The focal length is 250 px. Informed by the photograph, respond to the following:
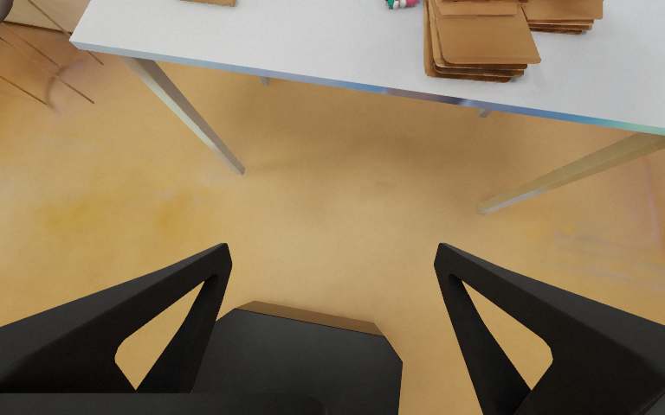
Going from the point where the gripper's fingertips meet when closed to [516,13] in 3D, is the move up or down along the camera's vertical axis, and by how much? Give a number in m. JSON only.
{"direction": "up", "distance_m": 0.367}

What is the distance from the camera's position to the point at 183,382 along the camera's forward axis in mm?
84

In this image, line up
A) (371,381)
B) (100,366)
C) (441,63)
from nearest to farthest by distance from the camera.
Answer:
(100,366)
(441,63)
(371,381)

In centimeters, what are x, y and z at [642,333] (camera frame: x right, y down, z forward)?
(6.1, 2.5, 4.8)

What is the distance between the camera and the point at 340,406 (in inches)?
28.13

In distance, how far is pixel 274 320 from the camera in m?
0.772

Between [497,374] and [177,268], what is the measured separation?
115 mm

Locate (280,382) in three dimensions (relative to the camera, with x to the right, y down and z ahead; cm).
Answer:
(-15.5, 52.0, 72.9)

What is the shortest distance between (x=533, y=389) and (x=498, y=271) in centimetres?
3.1

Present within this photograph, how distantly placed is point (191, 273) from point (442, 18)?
0.558 m

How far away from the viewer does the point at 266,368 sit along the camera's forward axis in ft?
2.423

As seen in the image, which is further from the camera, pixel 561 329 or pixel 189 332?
pixel 189 332

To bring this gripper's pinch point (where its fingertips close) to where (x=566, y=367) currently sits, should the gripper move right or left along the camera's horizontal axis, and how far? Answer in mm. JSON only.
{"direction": "right", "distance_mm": 52}

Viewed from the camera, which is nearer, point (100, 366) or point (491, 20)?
point (100, 366)

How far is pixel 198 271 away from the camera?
3.60 inches

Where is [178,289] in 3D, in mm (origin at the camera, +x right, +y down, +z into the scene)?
(-50, 27, 81)

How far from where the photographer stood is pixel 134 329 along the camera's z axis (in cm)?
6.4

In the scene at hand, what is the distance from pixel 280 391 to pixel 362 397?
24.2 cm

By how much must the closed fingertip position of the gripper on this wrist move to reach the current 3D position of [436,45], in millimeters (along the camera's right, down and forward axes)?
(180, -302, 306)

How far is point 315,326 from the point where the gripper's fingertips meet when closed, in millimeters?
739

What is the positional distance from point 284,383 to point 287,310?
22.1 cm

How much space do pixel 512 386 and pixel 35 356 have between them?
4.87 inches

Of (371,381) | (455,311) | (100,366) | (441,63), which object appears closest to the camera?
(100,366)

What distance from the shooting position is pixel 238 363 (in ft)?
2.434

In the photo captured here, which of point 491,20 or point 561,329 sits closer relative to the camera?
point 561,329

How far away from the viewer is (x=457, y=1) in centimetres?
44.7

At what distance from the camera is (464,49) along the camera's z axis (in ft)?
1.334
